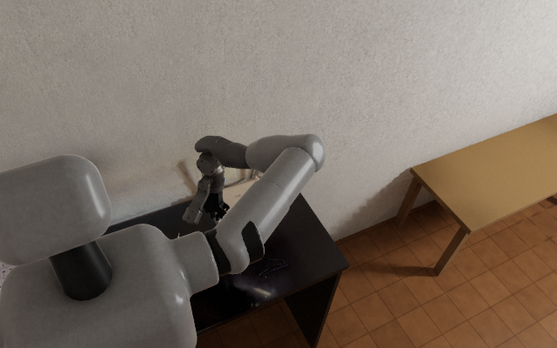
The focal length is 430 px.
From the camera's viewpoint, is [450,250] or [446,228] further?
[446,228]

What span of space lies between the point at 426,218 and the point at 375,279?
532 millimetres

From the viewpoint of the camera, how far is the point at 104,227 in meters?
0.56

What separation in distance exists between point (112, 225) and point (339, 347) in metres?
1.14

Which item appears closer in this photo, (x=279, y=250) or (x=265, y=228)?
(x=265, y=228)

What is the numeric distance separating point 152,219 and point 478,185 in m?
1.49

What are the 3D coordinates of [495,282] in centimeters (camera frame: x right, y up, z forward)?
(110.9, -55.3, 219.5)

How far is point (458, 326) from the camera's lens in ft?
6.63

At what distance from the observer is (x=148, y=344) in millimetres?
646

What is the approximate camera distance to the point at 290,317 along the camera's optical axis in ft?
6.57

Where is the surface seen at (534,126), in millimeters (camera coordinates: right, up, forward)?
(1407, 260, 2358)

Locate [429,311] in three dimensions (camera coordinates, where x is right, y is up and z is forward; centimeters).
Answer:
(72.5, -66.2, 206.3)

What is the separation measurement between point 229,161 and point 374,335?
51.00 inches

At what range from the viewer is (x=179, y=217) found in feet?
4.71

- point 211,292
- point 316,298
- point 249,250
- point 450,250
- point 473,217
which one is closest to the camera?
point 249,250

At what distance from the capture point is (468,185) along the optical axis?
6.650ft

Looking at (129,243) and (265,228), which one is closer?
(129,243)

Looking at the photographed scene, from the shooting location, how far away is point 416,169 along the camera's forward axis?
2079 mm

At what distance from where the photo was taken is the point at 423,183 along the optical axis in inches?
80.20

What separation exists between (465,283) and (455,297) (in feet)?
0.36

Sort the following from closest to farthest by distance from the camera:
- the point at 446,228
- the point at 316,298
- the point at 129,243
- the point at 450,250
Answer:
the point at 129,243
the point at 316,298
the point at 450,250
the point at 446,228

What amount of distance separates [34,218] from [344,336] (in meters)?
1.71

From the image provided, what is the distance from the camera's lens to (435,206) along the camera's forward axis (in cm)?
250.9
